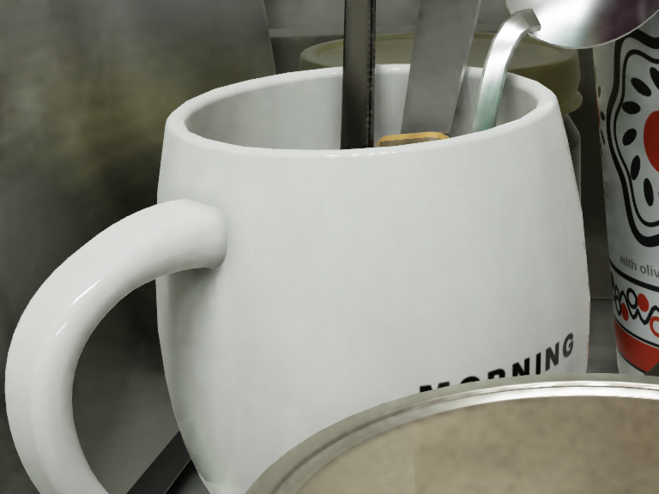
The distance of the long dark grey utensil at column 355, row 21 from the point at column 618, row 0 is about 63 mm.
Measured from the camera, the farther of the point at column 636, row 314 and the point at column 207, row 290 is the point at column 636, row 314.
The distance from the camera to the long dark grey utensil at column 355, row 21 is 331 mm.
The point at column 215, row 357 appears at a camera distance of 278 mm.
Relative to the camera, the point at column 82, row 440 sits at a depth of 309 mm.
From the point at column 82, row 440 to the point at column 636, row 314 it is 163 mm.
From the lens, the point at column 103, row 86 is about 329 mm away.
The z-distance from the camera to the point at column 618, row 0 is 310 mm.
